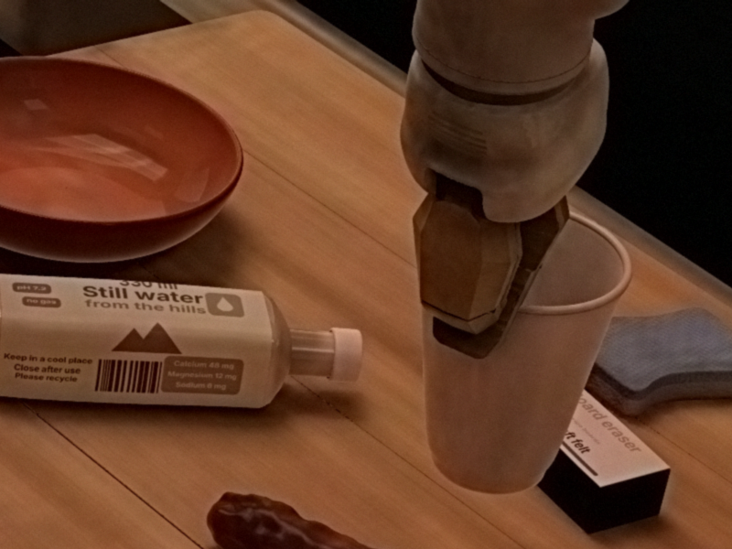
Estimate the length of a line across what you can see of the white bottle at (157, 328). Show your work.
Physical size ≈ 6.9 cm
Edge pixels: (153, 404), (160, 282)
Size in pixels = sqrt((160 - 153)^2 + (404 - 282)^2) = 122 px
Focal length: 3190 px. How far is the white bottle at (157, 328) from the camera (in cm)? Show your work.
Distance from the camera = focal length * physical size / size in pixels = 3190 * 6.9 / 122 = 180.4 cm
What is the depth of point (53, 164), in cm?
194.8
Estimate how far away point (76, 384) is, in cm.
173.2
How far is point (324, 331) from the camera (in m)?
1.782
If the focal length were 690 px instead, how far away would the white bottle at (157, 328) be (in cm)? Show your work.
Distance from the camera = focal length * physical size / size in pixels = 690 * 6.9 / 122 = 39.0 cm
